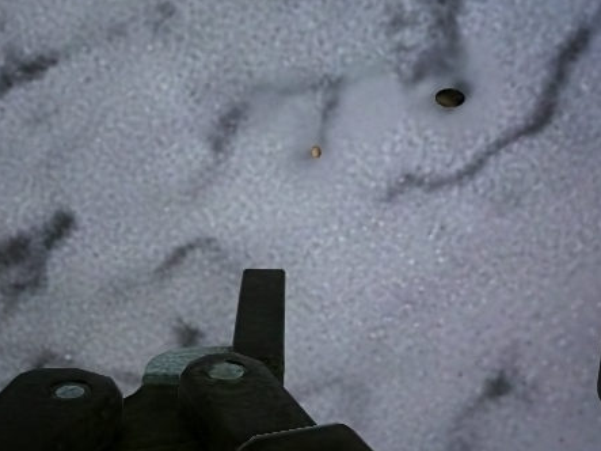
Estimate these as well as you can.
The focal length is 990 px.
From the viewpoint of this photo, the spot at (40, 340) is 10.4 inches away.
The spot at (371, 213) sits 10.1 inches from the camera.
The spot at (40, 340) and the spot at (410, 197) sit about 4.2 inches from each other.
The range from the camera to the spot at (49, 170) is 9.8 inches.
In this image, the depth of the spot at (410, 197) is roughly 10.0 inches.
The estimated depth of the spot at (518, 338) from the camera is 10.5 inches.
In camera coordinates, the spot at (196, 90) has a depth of 9.6 inches.
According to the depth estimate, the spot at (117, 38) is 9.5 inches from the camera.
